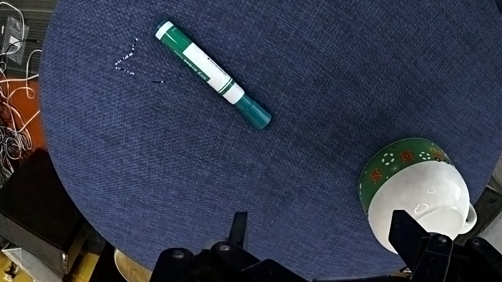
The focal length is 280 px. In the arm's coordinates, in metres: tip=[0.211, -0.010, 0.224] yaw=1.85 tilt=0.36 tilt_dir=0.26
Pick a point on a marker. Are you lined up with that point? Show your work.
Marker: at (195, 55)
Spot straight below the gripper: (301, 124)
Error right in the image ~ -0.094 m
Error up in the image ~ 0.073 m
Image right, in the arm's axes = (cos(yaw), sin(yaw)) = (cos(1.85), sin(1.85)) = (-0.276, 0.961)
Image up, in the arm's axes = (-sin(yaw), cos(yaw)) = (-0.961, -0.276)
Move = error right * image right + error up * image up = -0.094 * (-0.276, 0.961) + 0.073 * (-0.961, -0.276) = (-0.044, -0.110) m
Goal = tip + move = (0.211, -0.010) + (-0.044, -0.110) = (0.167, -0.120) m
Length of the move = sqrt((-0.044)**2 + (-0.110)**2) = 0.118 m
Lined up (within 0.02 m)? 0.118 >= 0.02, so no
